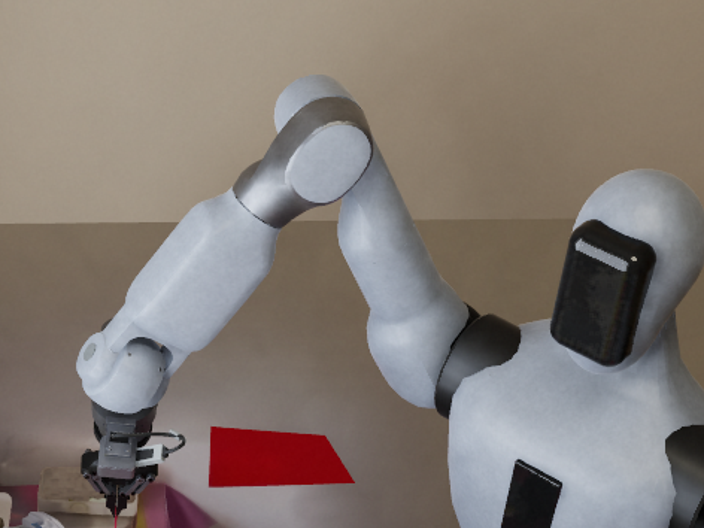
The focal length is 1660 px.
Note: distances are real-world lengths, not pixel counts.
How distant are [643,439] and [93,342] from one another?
61.6 centimetres

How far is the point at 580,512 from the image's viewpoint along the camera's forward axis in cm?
180.5

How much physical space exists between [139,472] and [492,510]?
43.7 cm

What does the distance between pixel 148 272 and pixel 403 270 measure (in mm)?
282

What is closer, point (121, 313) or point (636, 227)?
point (636, 227)

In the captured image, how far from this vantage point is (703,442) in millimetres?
1794

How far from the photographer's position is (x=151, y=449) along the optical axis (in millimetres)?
1874

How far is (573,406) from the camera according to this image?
1830 millimetres

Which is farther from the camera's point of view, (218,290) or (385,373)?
(385,373)

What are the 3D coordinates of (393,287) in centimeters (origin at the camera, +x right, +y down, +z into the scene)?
(4.6, 2.6, 186.4)

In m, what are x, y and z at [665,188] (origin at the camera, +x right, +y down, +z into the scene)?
(0.319, -0.076, 1.699)

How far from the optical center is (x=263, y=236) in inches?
70.44

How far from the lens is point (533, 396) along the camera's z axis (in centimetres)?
184.6

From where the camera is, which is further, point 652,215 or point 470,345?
point 470,345

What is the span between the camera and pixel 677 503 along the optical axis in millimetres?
1776

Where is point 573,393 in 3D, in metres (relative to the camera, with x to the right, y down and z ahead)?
(0.245, 0.143, 1.839)

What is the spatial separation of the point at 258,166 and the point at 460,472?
0.434 metres

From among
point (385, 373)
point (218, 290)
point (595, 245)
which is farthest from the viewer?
point (385, 373)

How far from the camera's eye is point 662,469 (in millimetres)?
1781

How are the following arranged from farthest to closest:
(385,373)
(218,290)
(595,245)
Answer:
1. (385,373)
2. (218,290)
3. (595,245)

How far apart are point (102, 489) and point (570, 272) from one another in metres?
0.677

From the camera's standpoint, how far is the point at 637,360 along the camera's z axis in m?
1.773

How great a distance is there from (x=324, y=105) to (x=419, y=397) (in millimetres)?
403
